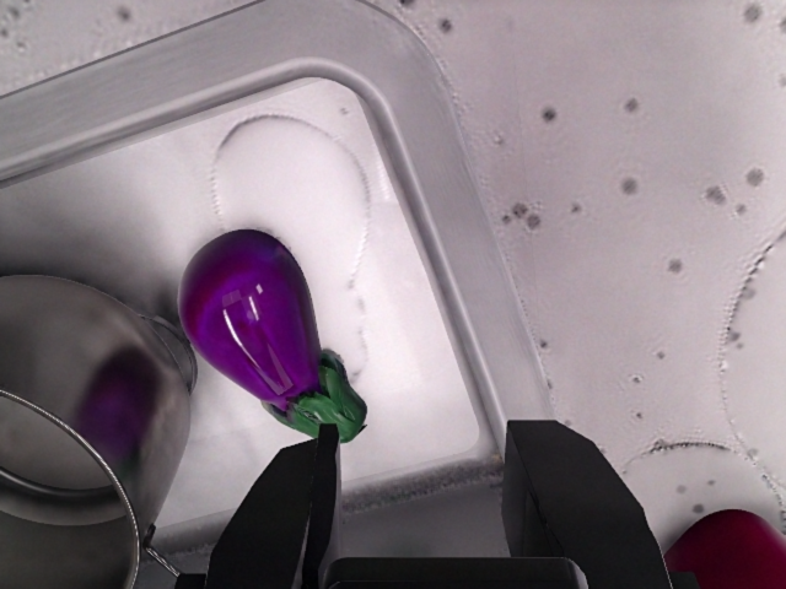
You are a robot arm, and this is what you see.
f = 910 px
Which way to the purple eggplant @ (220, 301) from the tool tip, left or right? left
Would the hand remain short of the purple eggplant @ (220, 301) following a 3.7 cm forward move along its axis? yep
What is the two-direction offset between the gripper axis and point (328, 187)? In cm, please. 2.5 cm to the left, then 1.9 cm up
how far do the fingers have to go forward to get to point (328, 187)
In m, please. 0.111 m
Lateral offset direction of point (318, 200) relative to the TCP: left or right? left
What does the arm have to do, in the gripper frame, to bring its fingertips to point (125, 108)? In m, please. 0.060 m to the left, then 0.059 m up, then 0.042 m forward
